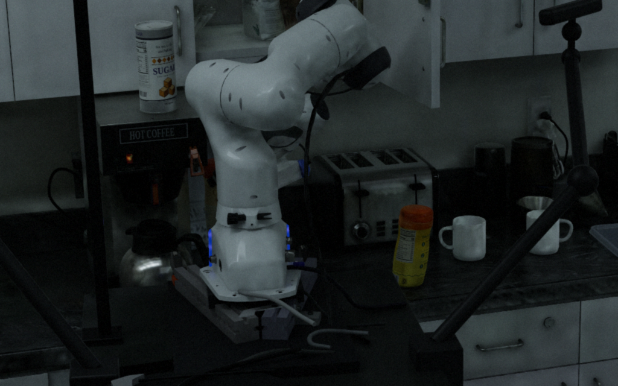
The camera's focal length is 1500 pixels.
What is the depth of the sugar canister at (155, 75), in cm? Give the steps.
True size ≈ 19.5 cm
Endpoints: (153, 20), (158, 113)
Size in pixels = √((158 - 153)² + (113 - 20)²) = 93 px
Distance = focal length · true size / size in pixels = 1500 · 19.5 / 93 = 314.5 cm
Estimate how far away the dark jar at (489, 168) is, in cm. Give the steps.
True size ≈ 18.7 cm
Endpoints: (489, 142), (489, 215)
Size in pixels = 215 - 142 = 73 px
Distance = focal length · true size / size in pixels = 1500 · 18.7 / 73 = 384.2 cm
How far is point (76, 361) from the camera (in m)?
2.484
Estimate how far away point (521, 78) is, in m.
3.882
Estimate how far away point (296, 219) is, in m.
3.802
